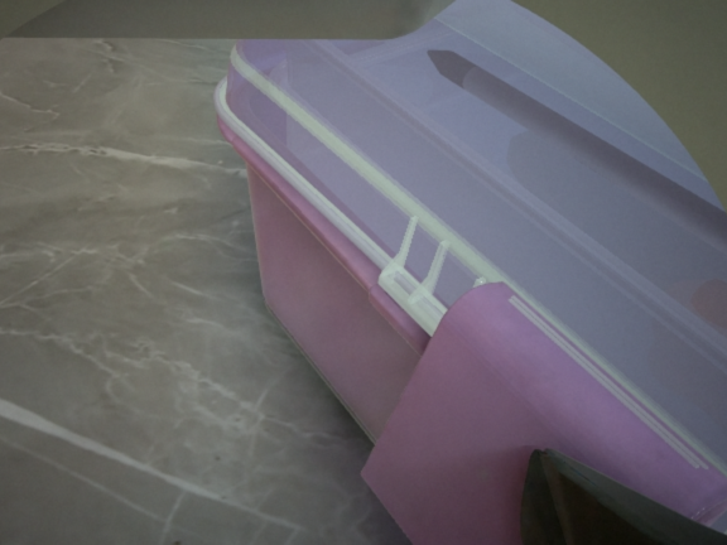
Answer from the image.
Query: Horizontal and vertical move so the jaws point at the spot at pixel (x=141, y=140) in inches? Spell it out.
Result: two inches to the left, zero inches up
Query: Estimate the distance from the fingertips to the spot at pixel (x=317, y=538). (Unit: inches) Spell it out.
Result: three inches
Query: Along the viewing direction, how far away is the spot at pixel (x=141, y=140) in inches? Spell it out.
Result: thirteen inches
